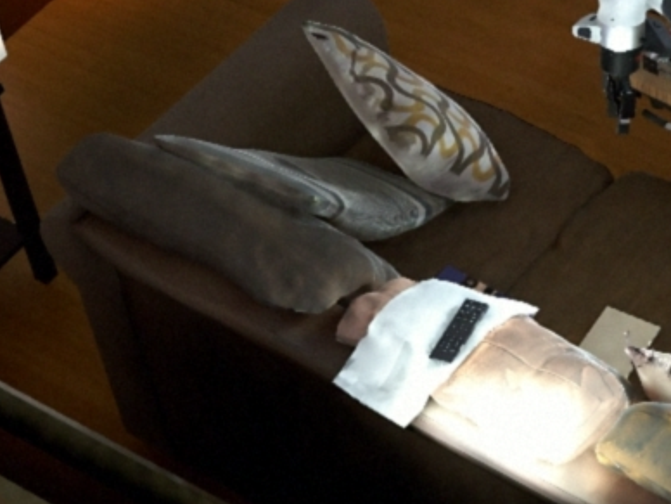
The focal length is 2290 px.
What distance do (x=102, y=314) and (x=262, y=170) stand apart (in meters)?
0.54

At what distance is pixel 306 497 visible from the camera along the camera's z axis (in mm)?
4721

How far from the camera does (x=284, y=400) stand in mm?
4493

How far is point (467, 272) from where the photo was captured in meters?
4.75

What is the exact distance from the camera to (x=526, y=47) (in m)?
5.88

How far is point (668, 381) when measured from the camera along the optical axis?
13.366ft

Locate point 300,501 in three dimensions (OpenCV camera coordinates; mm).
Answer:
(-73, 514, 4755)

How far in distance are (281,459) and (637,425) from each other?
100.5 cm

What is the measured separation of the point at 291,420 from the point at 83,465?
2.416 feet

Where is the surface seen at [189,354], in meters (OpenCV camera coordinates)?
(-0.294, 0.205, 4.642)

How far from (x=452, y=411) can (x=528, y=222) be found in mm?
849

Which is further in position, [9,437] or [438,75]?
[438,75]

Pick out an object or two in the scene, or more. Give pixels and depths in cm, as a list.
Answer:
- black remote control [455, 329]: 412.5 cm
- gray pillow [298, 180]: 448.1 cm
- white cloth [383, 387]: 411.5 cm

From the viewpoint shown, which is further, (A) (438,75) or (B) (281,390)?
(A) (438,75)

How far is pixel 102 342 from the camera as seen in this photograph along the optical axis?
487.3cm

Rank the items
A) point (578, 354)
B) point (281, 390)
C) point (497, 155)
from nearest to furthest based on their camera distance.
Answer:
point (578, 354) < point (281, 390) < point (497, 155)

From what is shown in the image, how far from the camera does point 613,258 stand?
15.421ft

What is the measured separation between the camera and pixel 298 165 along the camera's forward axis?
4734 millimetres
